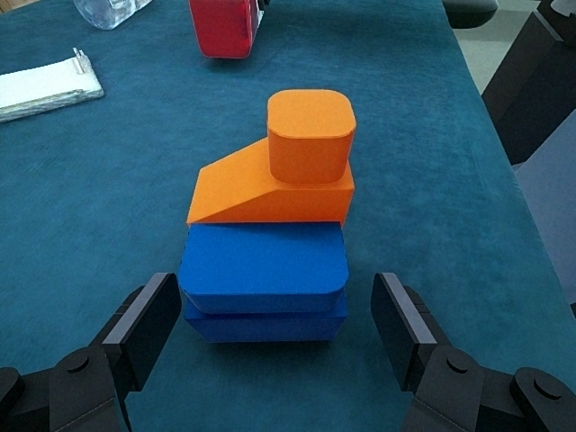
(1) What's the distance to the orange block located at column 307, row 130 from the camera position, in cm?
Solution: around 7.8 cm
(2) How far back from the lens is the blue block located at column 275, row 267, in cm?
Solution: around 9.3 cm
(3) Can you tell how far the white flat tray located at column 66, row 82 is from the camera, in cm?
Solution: around 27.6 cm
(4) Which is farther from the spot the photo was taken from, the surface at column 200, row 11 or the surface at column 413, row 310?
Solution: the surface at column 200, row 11
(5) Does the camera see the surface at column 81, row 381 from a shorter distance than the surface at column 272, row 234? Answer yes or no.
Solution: yes
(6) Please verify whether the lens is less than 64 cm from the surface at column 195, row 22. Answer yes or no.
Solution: yes
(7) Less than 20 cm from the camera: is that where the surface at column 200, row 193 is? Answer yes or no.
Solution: yes
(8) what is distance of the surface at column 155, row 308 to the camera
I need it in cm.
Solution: around 9.5 cm
